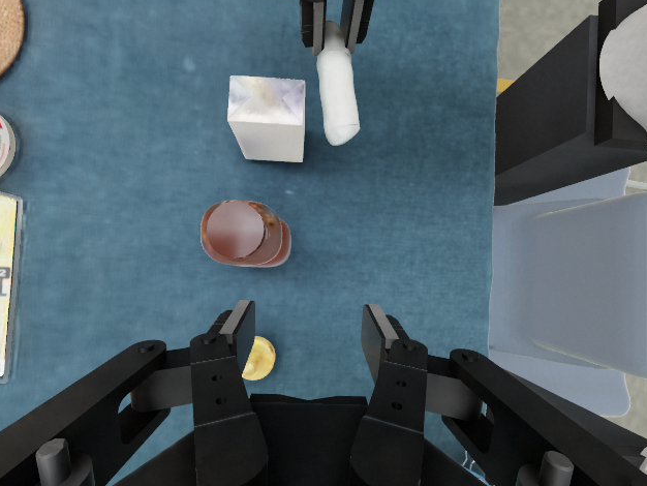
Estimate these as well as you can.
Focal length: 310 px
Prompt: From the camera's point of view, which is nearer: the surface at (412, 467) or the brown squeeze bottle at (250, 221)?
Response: The surface at (412, 467).

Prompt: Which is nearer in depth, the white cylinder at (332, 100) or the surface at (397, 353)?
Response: I'd say the surface at (397, 353).

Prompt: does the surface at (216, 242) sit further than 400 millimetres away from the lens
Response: no

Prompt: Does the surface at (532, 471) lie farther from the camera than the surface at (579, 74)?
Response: no

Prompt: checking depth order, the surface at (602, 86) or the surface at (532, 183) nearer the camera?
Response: The surface at (602, 86) is in front.

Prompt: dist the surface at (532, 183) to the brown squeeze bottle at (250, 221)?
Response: approx 559 millimetres

